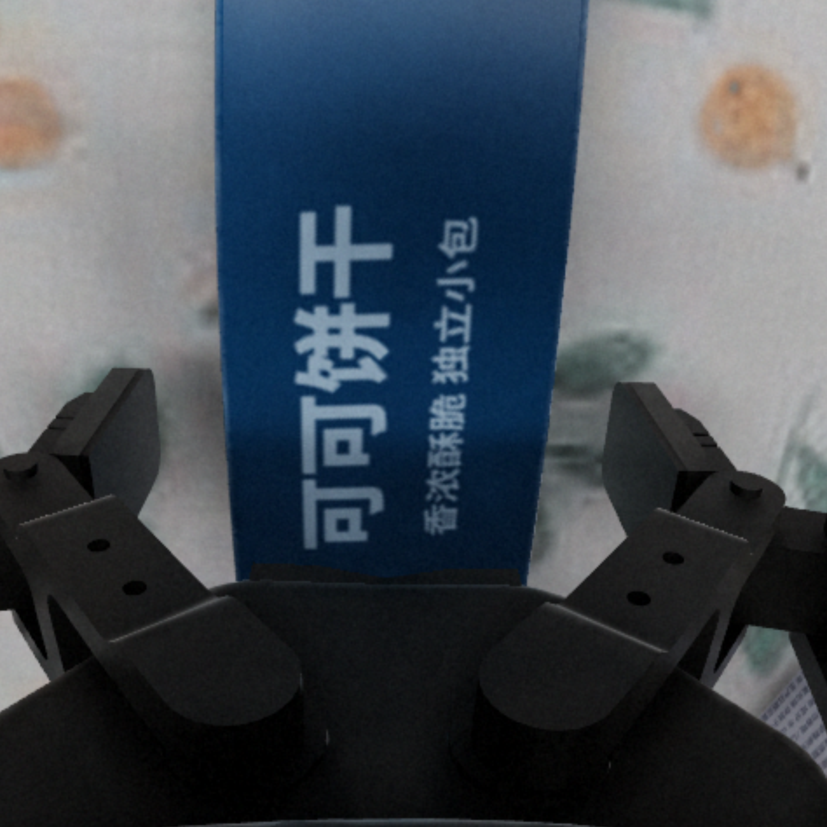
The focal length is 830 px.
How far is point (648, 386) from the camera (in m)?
0.146
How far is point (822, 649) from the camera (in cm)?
10.5
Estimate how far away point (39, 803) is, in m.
0.057
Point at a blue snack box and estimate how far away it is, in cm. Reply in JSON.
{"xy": [388, 464], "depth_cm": 12.8}
